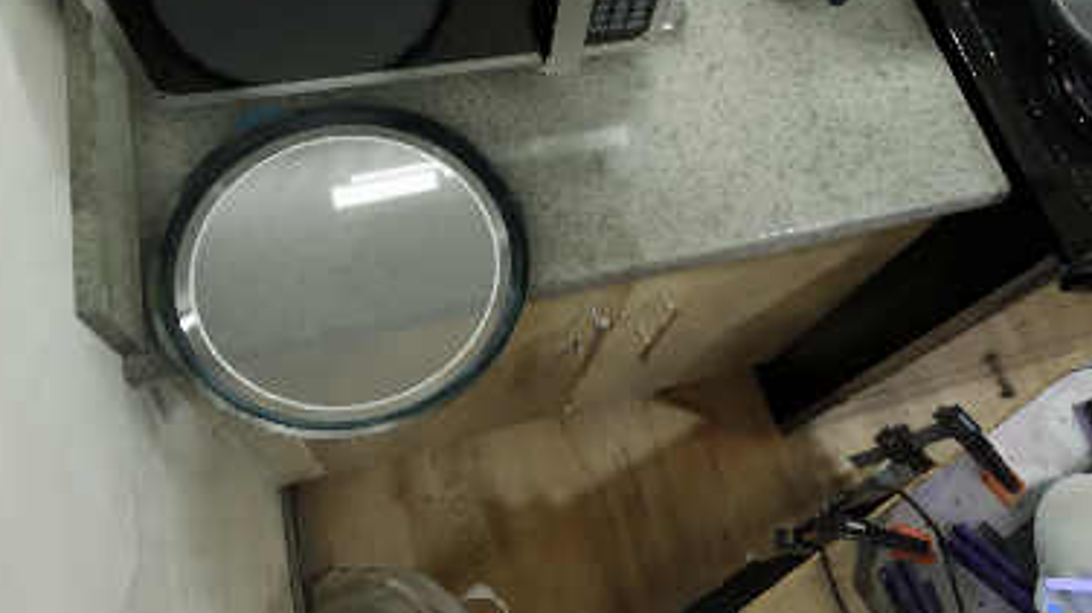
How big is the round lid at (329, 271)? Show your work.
Real size ≈ 30.9 cm
Edge pixels: (148, 271), (528, 271)
Apparent size = 528 − 148 = 380 px
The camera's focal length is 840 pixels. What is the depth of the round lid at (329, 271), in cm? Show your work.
Depth = focal length × real size ÷ apparent size = 840 × 30.9 ÷ 380 = 68.3 cm
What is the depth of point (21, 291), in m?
0.50
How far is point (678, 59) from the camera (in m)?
0.91
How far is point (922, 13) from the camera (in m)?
1.02
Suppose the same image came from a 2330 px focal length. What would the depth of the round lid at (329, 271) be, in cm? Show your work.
Depth = focal length × real size ÷ apparent size = 2330 × 30.9 ÷ 380 = 189.5 cm
